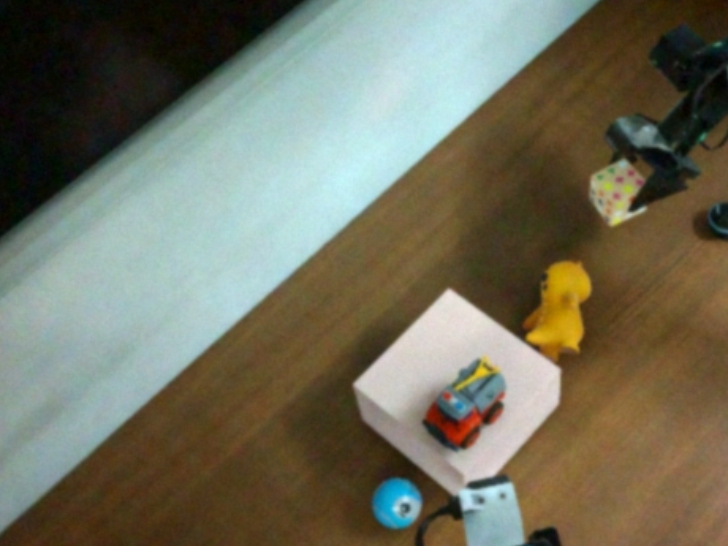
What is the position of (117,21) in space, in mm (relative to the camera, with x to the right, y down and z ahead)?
(-251, -257, 1100)

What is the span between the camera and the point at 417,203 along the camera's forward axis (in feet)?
5.222

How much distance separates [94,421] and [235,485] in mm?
203

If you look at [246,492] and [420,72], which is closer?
[246,492]

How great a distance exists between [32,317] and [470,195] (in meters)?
0.673

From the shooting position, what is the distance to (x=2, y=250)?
1155 mm

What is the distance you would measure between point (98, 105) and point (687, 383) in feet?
2.663

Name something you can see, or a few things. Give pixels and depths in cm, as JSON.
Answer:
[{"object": "small black disc", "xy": [727, 227], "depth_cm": 146.8}, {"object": "cream patterned cube", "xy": [608, 190], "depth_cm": 141.0}, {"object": "blue ball", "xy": [402, 500], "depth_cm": 128.7}]

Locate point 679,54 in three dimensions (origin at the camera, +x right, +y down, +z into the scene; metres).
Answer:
(0.403, -0.279, 1.347)

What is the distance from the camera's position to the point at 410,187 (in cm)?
160.9

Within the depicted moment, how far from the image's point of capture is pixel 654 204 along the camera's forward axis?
5.041 ft

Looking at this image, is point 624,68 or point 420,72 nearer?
point 420,72

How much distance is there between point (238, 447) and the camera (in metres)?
1.417

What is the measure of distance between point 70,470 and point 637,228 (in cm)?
85.2

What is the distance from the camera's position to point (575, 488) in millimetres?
1327

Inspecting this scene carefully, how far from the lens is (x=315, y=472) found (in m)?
1.384

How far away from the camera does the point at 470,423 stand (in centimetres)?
123.4

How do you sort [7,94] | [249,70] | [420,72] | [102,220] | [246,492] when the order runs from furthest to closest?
[420,72], [246,492], [249,70], [102,220], [7,94]
